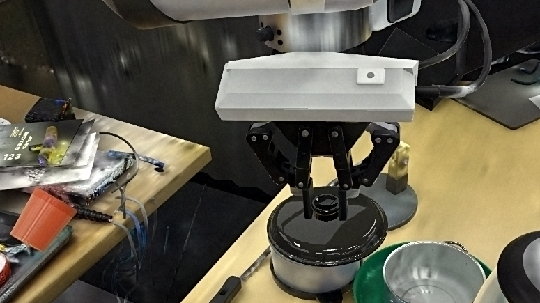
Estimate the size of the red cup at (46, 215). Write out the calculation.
Physical size ≈ 8.5 cm
Endpoints: (30, 245), (57, 198)
Size in the image = √((57 − 30)² + (245 − 198)²) = 54 px
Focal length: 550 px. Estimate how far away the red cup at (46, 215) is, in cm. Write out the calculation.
Distance from the camera = focal length × physical size ÷ size in the image = 550 × 8.5 ÷ 54 = 86.6 cm
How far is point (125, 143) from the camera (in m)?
1.180
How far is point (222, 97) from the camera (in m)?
0.372
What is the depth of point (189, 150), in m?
1.151
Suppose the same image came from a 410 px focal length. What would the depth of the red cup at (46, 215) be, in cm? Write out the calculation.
Distance from the camera = focal length × physical size ÷ size in the image = 410 × 8.5 ÷ 54 = 64.5 cm
